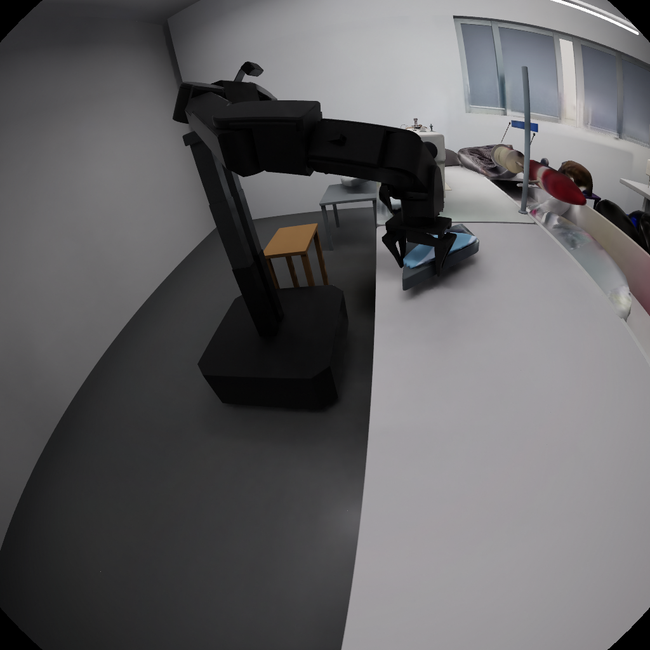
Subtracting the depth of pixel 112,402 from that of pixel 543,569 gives -1316 millimetres.
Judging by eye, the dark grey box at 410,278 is 482 millimetres from the camera.
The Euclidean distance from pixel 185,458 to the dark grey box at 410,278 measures 1227 millimetres.
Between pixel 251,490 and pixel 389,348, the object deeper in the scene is pixel 251,490.
